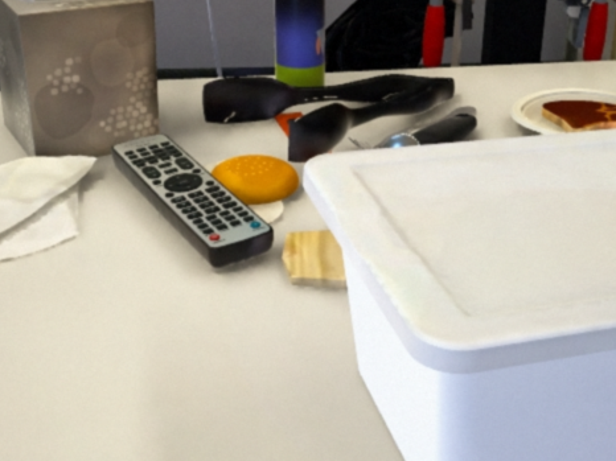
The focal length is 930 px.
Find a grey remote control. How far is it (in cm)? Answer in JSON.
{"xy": [222, 214], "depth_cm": 66.1}
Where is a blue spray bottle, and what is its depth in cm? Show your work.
Position in the image: (304, 33)
Edge pixels: (275, 20), (325, 20)
Size in the image = 325 − 275 = 50 px
True size ≈ 4.9 cm
Depth = focal length × true size / size in the image = 930 × 4.9 / 50 = 91.1 cm
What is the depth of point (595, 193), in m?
0.478
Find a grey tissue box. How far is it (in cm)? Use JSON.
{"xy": [106, 61], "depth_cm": 77.1}
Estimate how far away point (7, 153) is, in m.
0.806
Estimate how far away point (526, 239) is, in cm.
42.8
